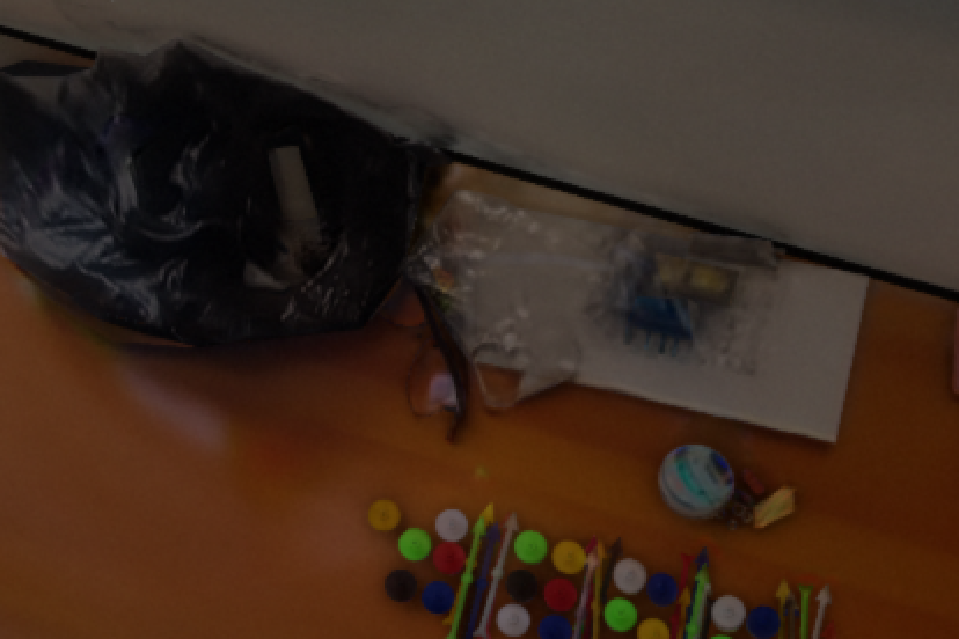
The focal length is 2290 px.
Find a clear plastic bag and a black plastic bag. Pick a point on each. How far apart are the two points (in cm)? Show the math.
Clear plastic bag: at (552, 278), depth ≈ 177.3 cm
Black plastic bag: at (82, 163), depth ≈ 181.2 cm
Offset across the image ≈ 37.7 cm
Depth offset = 181.2 − 177.3 = 3.9 cm
Straight-line distance = √(offset across the image² + depth offset²) = √(37.7² + 3.9²) = 37.9 cm
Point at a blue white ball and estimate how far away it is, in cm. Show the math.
Pixel: (700, 487)
Opposite edges: (660, 465), (775, 519)
Size in the image = √((775 − 660)² + (519 − 465)²) = 127 px
True size ≈ 9.4 cm
Depth = focal length × true size ÷ size in the image = 2290 × 9.4 ÷ 127 = 169.5 cm
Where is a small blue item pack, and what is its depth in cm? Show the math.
Pixel: (672, 309)
Opposite edges: (673, 362), (699, 231)
Size in the image = √((699 − 673)² + (362 − 231)²) = 134 px
True size ≈ 10.2 cm
Depth = focal length × true size ÷ size in the image = 2290 × 10.2 ÷ 134 = 174.3 cm
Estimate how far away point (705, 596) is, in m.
1.710
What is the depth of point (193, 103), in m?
1.779
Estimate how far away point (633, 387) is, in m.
1.764
